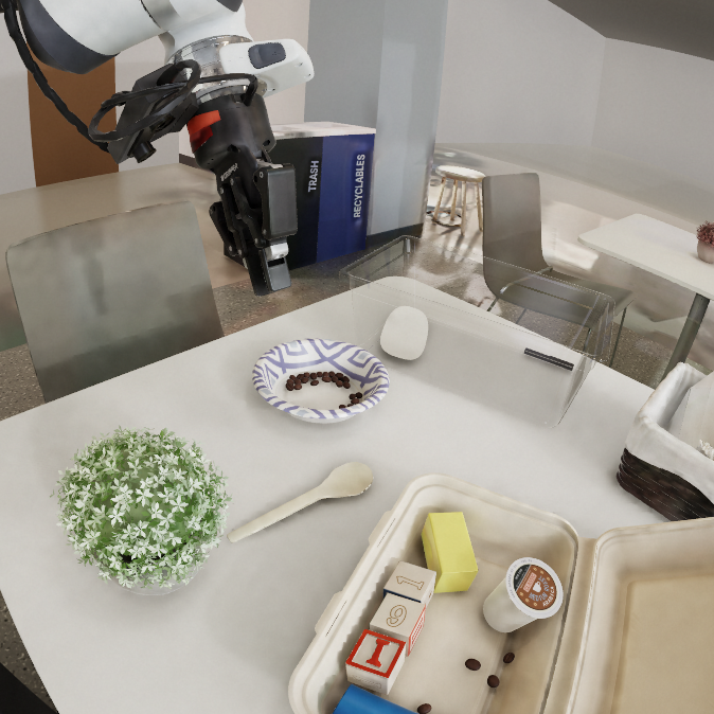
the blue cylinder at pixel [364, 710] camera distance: 250 mm
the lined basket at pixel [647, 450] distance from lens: 432 mm
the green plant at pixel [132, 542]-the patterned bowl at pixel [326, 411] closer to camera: The green plant
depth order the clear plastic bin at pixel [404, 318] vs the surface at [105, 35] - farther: The clear plastic bin at pixel [404, 318]
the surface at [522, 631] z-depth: 328 mm
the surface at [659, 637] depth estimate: 277 mm
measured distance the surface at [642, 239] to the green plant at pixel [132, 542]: 1575 mm
